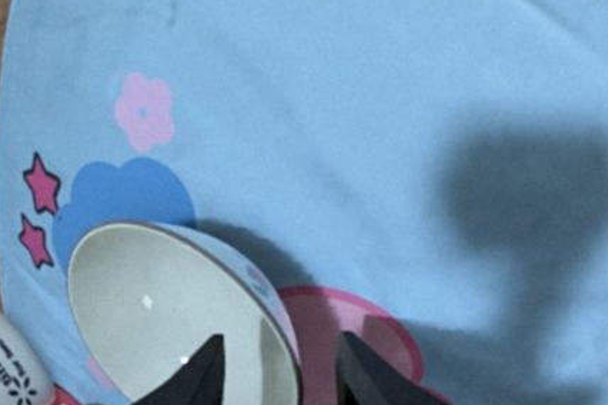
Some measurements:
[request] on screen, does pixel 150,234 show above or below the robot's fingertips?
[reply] above
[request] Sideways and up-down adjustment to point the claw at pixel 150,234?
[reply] left by 42 mm, up by 23 mm
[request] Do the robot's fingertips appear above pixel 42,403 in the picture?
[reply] yes
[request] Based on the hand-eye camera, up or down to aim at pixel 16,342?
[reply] down
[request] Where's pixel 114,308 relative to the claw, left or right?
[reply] left
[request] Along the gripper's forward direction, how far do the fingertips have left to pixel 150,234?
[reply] 28 mm
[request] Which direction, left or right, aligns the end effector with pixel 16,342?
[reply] left
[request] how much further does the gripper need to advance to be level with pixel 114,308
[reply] 33 mm
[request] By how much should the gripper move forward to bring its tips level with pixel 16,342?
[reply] 99 mm
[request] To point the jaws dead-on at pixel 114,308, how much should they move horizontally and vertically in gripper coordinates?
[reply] left by 64 mm, down by 12 mm
